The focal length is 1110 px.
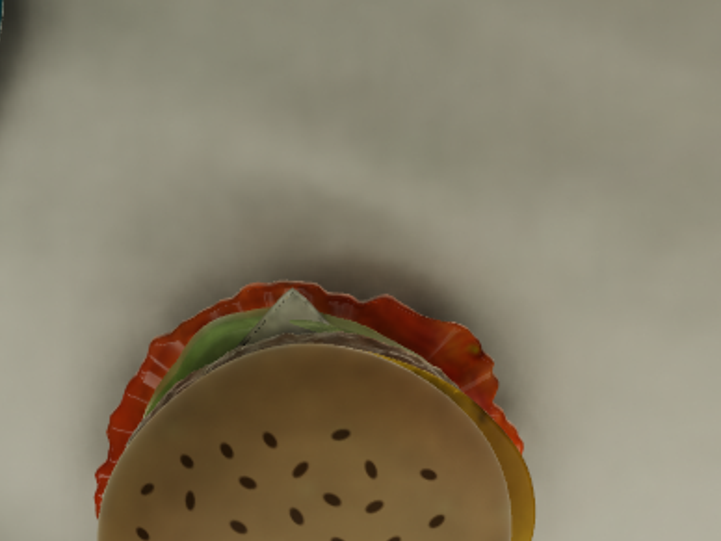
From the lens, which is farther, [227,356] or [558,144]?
[558,144]

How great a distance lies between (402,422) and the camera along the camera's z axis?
0.557ft

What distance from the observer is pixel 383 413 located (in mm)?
170

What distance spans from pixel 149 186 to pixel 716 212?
0.113 m

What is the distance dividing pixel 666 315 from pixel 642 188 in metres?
0.026

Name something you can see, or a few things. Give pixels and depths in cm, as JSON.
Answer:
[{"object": "toy hamburger", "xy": [367, 536], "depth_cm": 16.5}]

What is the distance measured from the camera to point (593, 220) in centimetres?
22.1

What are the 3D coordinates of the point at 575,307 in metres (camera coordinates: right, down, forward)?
(0.044, 0.008, 0.223)

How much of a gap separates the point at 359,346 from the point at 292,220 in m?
0.042

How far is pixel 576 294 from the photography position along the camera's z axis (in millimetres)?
223

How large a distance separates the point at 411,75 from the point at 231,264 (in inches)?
2.05

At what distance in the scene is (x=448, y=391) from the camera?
182 mm

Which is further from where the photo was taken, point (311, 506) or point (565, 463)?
point (565, 463)

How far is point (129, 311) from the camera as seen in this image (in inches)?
8.87

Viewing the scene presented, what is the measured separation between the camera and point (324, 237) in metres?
0.222

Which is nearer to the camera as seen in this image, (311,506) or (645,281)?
(311,506)

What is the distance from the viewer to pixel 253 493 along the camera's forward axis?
166 mm

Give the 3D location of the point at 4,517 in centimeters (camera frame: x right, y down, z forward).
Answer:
(-7.4, 5.2, 23.3)
